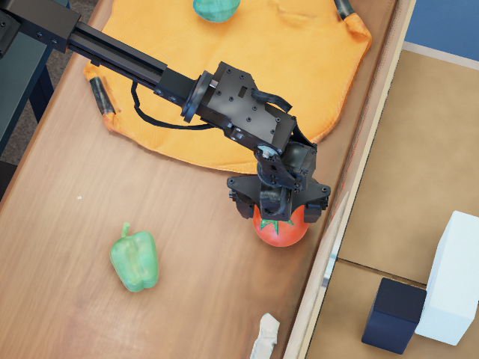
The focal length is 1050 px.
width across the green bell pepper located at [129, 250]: 5 cm
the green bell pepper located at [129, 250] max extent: 7 cm
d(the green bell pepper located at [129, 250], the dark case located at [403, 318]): 31 cm
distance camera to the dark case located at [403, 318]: 88 cm
